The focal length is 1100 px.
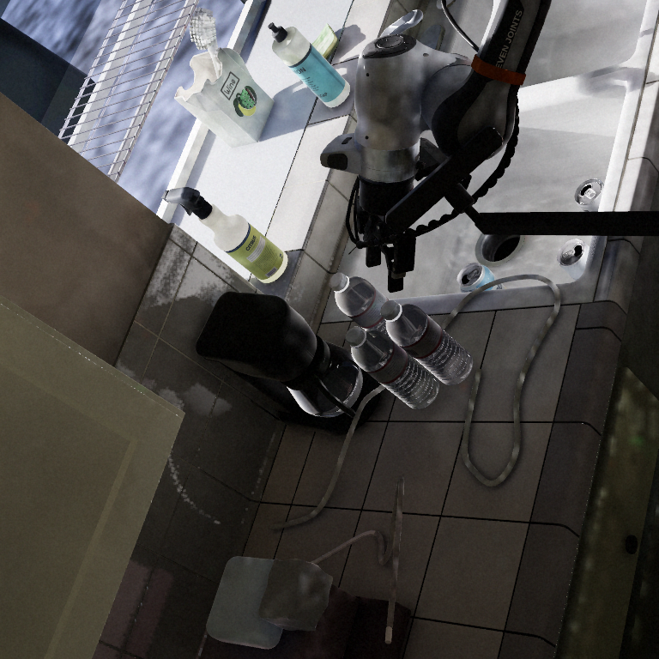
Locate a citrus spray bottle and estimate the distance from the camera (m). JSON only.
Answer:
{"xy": [232, 238], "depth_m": 1.934}

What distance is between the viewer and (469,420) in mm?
1678

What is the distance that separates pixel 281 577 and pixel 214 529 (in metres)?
0.381

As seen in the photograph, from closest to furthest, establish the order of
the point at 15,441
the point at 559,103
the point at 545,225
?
the point at 15,441, the point at 545,225, the point at 559,103

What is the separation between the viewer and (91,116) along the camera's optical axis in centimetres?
209.7

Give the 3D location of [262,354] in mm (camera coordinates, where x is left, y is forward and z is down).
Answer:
(103, 1681, 39)

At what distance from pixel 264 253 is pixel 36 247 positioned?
0.485 m

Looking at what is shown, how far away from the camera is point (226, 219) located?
193.6 centimetres

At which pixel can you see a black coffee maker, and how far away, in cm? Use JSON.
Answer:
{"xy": [250, 329], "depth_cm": 172.3}

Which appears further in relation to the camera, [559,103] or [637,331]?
[559,103]

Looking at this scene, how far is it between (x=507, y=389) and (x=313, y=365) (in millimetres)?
310

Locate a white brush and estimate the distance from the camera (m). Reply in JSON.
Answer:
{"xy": [204, 35], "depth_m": 2.162}

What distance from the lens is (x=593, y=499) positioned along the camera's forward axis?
5.102 feet

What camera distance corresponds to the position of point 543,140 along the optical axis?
206.3cm

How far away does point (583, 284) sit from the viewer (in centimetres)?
168.0

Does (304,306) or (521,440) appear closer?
(521,440)

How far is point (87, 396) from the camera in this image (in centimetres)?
126.1

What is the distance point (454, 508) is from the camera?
1.621 meters

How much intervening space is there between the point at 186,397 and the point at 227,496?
0.189m

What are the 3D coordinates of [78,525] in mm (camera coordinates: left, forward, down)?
(285, 1250, 223)
